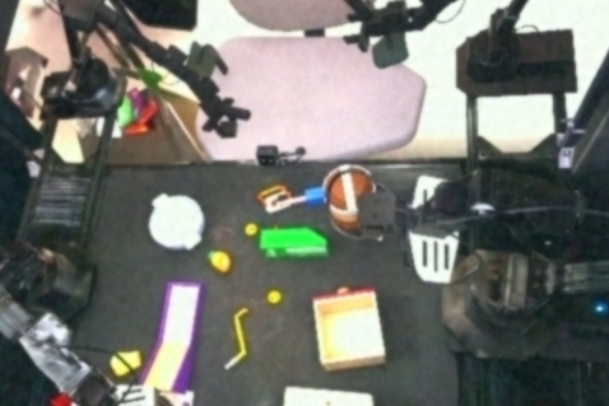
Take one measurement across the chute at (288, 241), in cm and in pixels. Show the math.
Real span ≈ 13.1 cm
Edges: (261, 242), (325, 240)
Span in the image = √((325 − 261)² + (242 − 240)²) = 64 px
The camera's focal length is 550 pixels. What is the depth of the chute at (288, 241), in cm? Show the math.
Distance = focal length × real span ÷ span in the image = 550 × 13.1 ÷ 64 = 112.6 cm
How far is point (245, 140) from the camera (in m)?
1.609
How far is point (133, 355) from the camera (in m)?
1.150
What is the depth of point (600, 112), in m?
0.968
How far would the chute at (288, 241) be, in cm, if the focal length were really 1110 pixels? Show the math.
Distance = focal length × real span ÷ span in the image = 1110 × 13.1 ÷ 64 = 227.2 cm
